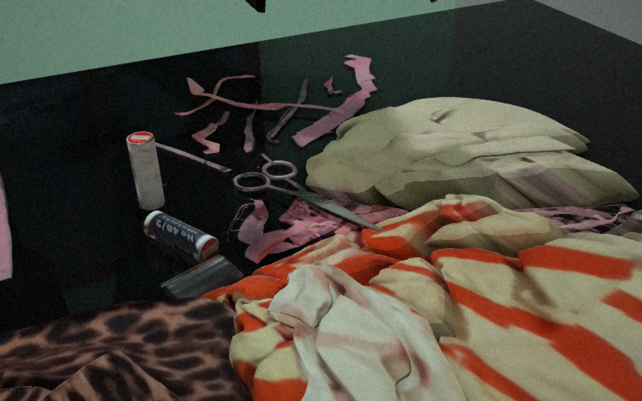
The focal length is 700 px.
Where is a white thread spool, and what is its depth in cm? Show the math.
Pixel: (142, 171)
Opposite edges: (138, 132), (154, 209)
Span in the image = √((154 − 138)² + (209 − 132)²) = 79 px
Real span ≈ 6.2 cm
Distance = focal length × real span / span in the image = 700 × 6.2 / 79 = 54.9 cm
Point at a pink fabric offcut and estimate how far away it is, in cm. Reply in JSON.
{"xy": [352, 103], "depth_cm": 69.7}
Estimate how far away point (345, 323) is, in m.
0.360
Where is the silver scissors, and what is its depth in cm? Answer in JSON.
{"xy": [302, 193], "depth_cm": 54.7}
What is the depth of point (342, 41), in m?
0.844
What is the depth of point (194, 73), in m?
0.769
